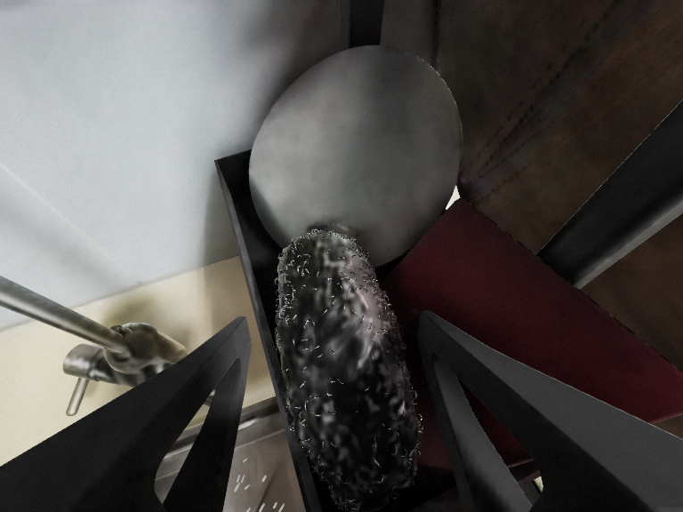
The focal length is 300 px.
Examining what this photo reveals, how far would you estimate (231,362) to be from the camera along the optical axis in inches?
3.58

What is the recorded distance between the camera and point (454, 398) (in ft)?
0.316

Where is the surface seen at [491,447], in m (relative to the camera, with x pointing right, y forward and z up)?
(0.041, 0.089, -0.053)

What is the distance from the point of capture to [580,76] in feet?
0.414

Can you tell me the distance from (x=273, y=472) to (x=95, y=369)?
12.56 inches

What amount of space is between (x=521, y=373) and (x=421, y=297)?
6.6 centimetres

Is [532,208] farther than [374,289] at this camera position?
Yes

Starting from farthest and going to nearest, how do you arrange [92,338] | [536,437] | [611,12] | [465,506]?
[92,338]
[611,12]
[465,506]
[536,437]

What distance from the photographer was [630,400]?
8.6cm

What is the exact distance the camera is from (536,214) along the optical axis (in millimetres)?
184

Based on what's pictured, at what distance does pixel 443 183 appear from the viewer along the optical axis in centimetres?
14.0

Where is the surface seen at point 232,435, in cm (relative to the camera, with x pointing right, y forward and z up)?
(-3.4, 9.1, -5.6)

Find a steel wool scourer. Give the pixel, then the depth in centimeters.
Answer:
[375, 413], 10.4 centimeters

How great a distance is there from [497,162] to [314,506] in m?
0.203

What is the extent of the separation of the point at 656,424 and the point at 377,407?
6.18 inches

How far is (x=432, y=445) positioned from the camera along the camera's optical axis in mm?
122

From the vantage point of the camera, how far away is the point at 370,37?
17.5 centimetres

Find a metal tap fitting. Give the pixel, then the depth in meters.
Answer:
(80, 355), 0.165 meters

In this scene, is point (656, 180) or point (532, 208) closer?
point (656, 180)
